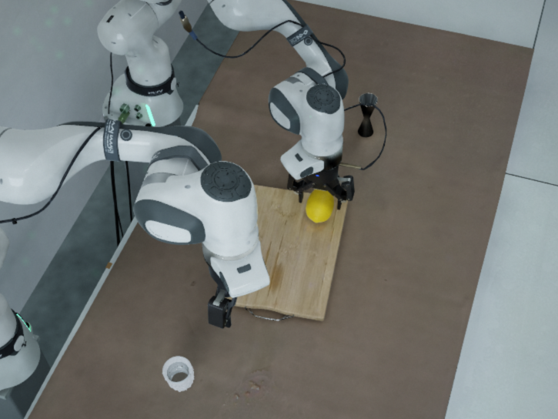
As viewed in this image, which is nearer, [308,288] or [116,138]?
[116,138]

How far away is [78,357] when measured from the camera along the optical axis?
1.74 meters

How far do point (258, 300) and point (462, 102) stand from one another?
792 millimetres

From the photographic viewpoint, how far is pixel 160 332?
1776 mm

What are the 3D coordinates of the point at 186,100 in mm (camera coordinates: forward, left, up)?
(3242, 361, 426)

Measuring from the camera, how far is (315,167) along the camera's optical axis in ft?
5.71

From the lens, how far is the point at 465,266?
1858mm

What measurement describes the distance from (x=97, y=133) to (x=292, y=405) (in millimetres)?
723

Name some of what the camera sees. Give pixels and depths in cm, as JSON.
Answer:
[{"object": "yellow lemon", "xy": [315, 211], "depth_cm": 187.7}, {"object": "metal jigger", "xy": [366, 127], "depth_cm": 207.8}]

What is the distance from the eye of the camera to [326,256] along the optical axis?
73.46 inches

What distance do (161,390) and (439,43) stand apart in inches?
48.52

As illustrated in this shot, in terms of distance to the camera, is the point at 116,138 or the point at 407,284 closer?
the point at 116,138

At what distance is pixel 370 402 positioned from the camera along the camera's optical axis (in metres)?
1.67

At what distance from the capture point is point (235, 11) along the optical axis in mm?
1669

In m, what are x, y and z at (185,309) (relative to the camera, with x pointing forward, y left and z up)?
(1.809, 0.205, -0.218)

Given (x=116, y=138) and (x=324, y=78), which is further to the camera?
(x=324, y=78)

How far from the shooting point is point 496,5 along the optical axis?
2.39 meters

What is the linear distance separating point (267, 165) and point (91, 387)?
68.9cm
